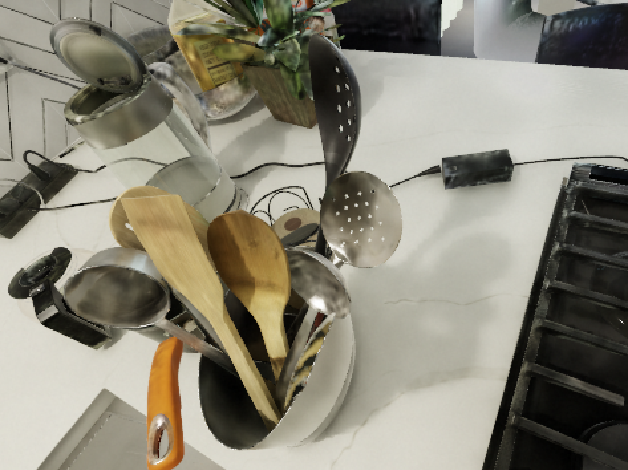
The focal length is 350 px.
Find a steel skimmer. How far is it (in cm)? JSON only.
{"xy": [356, 182], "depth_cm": 29.8}
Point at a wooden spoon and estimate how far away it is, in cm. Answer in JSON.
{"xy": [238, 231], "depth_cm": 24.3}
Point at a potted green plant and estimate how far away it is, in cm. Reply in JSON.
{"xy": [274, 60], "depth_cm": 66.0}
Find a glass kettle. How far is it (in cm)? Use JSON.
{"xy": [133, 132], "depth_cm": 47.0}
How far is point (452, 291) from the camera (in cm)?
48.8
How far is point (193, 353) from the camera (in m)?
0.50
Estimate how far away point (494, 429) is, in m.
0.38
